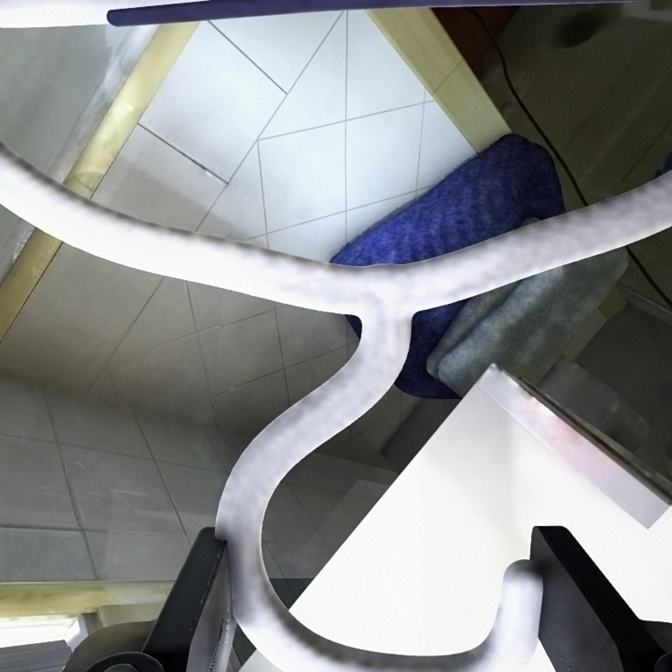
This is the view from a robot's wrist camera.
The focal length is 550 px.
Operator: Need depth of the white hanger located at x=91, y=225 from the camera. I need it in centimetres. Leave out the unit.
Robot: 9.6
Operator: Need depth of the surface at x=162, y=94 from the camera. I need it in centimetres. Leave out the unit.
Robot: 49.5
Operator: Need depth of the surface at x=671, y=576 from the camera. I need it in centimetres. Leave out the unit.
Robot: 27.1
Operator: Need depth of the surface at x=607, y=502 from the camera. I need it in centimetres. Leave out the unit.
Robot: 29.9
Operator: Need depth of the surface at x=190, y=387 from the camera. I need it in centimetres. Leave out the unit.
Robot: 69.9
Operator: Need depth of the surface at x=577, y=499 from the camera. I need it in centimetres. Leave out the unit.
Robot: 30.9
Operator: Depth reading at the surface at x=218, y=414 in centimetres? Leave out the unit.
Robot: 75.1
